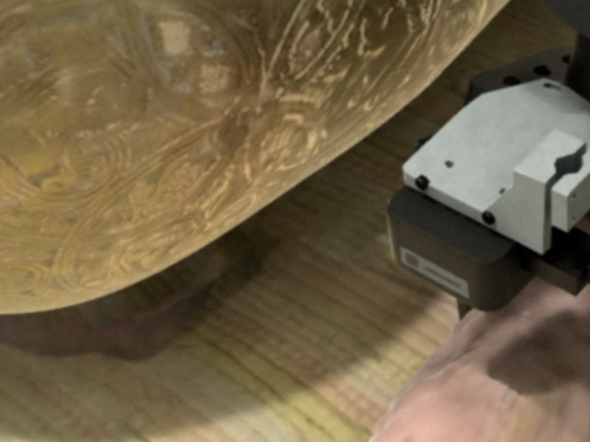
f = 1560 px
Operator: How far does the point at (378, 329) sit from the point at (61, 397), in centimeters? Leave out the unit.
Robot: 12.6
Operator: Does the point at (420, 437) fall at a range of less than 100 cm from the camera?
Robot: Yes
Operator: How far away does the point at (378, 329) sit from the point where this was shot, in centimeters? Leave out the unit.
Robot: 60.6
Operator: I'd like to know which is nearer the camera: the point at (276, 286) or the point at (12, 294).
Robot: point at (12, 294)
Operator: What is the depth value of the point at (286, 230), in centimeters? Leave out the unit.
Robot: 65.0
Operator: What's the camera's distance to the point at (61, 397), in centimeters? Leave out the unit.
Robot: 59.9
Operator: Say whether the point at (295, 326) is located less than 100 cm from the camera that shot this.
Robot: Yes
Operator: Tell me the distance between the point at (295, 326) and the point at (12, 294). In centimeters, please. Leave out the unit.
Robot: 13.7
